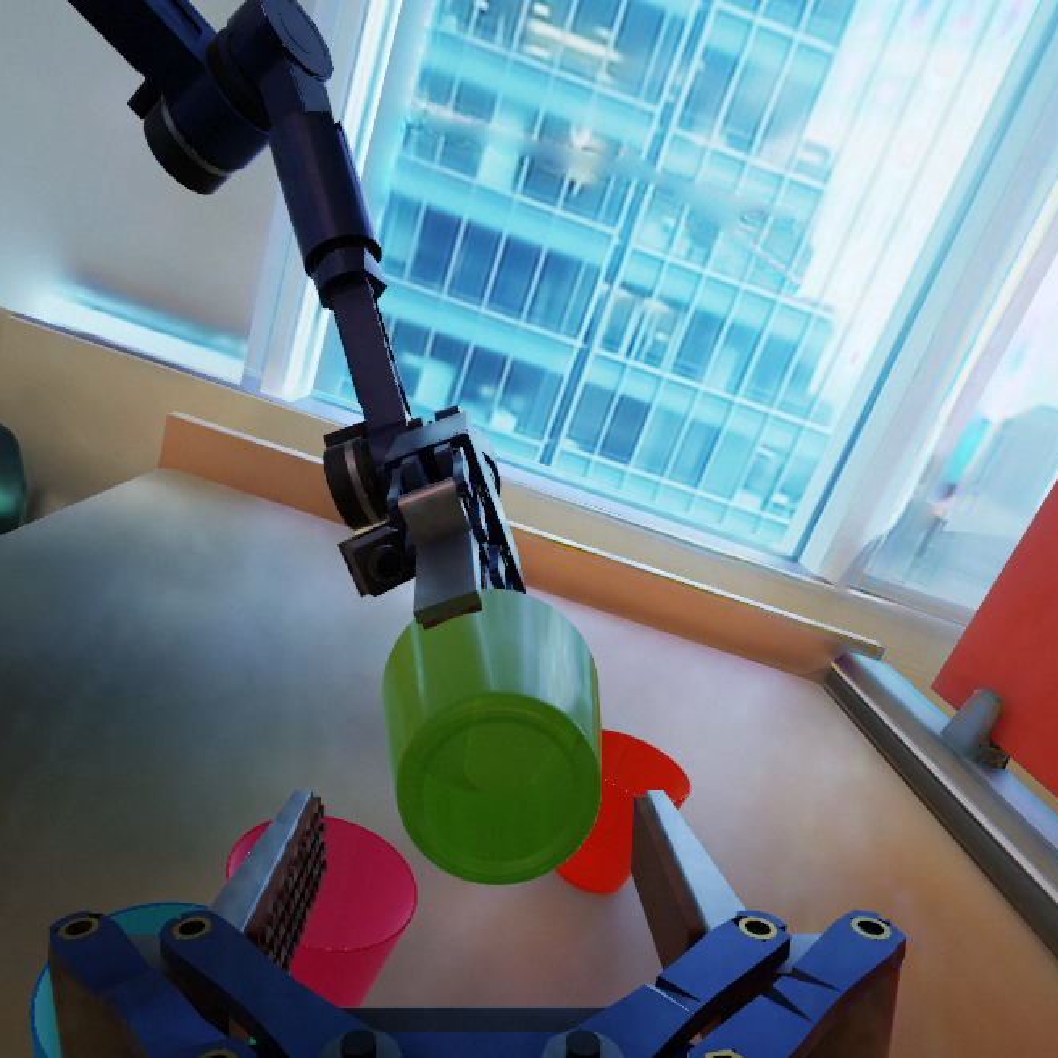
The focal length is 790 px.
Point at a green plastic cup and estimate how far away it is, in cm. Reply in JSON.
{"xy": [489, 808], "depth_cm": 20.3}
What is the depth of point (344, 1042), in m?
0.100
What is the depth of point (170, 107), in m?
0.640
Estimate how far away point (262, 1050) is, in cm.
10.9
